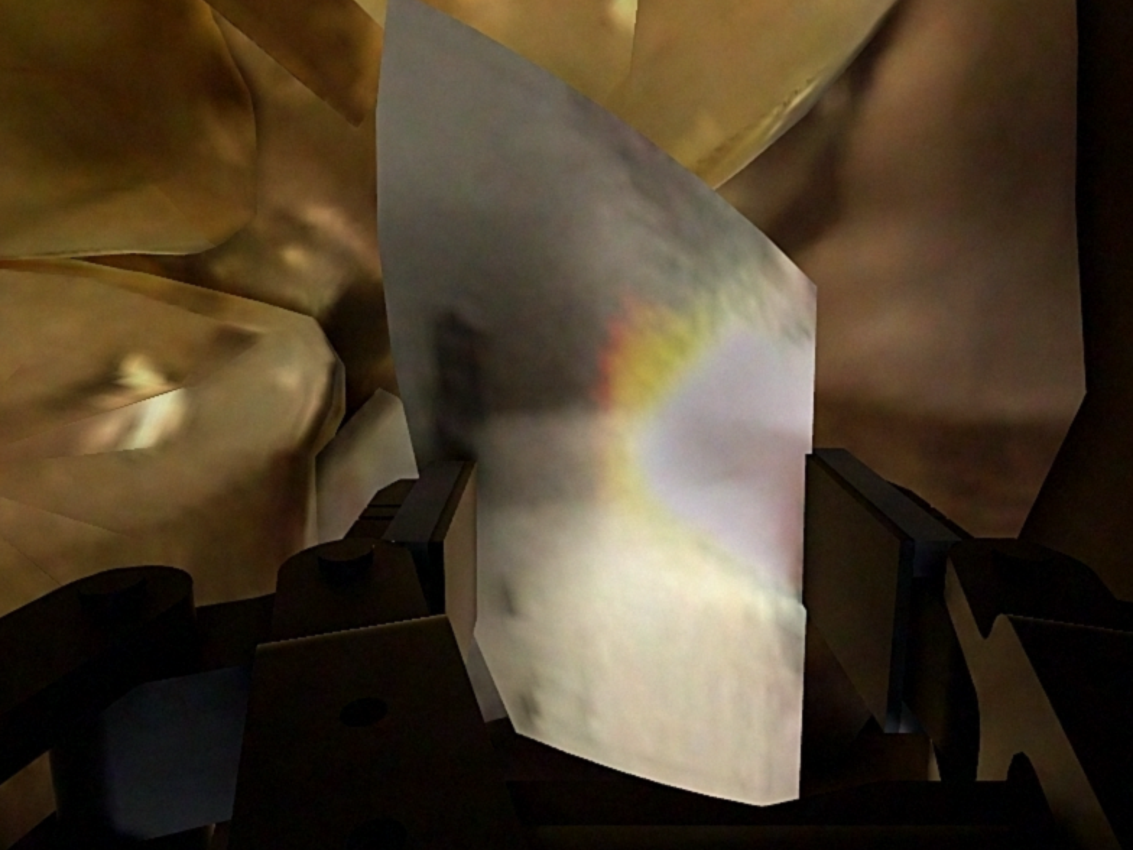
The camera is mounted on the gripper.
Q1. Planning a pinch grasp on the small white paper label near (659,652): how wide is it (centimeters)? Format: JSON
A1. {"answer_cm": 5.8}

Q2. What is the longest dimension of the small white paper label near (659,652) (centimeters)? Format: JSON
A2. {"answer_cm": 9.2}

Q3. For this image, determine the depth of the small white paper label near (659,652). I need it in centimeters. Format: JSON
A3. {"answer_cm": 10.6}

